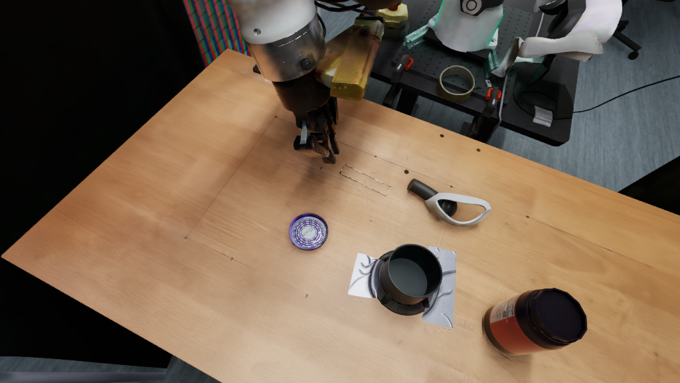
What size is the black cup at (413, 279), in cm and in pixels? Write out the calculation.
Physical span ≈ 16.6 cm
Edge pixels: (354, 265), (454, 290)
Span in the image = √((454 − 354)² + (290 − 265)²) = 103 px
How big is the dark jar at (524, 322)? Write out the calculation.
Physical span ≈ 13.2 cm
Edge pixels: (484, 329), (584, 313)
Span in the image = √((584 − 484)² + (329 − 313)²) = 101 px
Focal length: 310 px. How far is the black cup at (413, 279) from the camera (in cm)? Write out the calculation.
Distance from the camera = focal length × physical span ÷ span in the image = 310 × 16.6 ÷ 103 = 50.0 cm
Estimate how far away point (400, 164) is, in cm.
62.7
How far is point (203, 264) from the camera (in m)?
0.50
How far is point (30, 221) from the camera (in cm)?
53.5
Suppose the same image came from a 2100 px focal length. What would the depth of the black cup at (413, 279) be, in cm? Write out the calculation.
Distance from the camera = focal length × physical span ÷ span in the image = 2100 × 16.6 ÷ 103 = 338.4 cm
